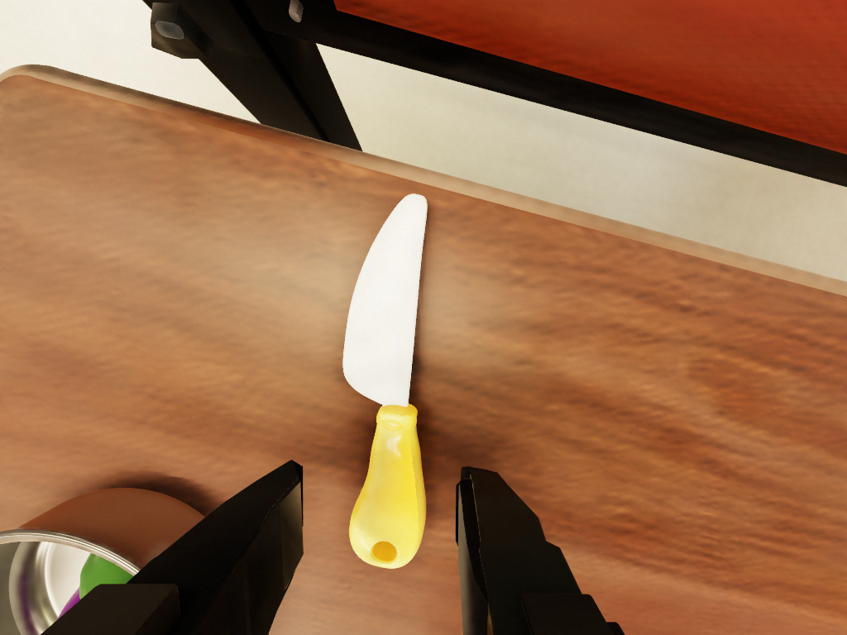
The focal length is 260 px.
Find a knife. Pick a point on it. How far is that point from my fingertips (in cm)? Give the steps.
Where the fingertips would meet: at (381, 495), depth ≈ 7.6 cm
Knife: at (381, 327), depth ≈ 9.3 cm
Forward = object depth − fingertip depth = 9.3 − 7.6 = 1.7 cm
Right of the fingertips ≈ -0.3 cm
Down from the fingertips ≈ -4.8 cm
Distance = √(forward² + right² + down²) = √(1.7² + (-0.3)² + (-4.8)²) = 5.1 cm
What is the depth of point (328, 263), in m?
0.097
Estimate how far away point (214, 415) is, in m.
0.102
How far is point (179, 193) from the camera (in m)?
0.095
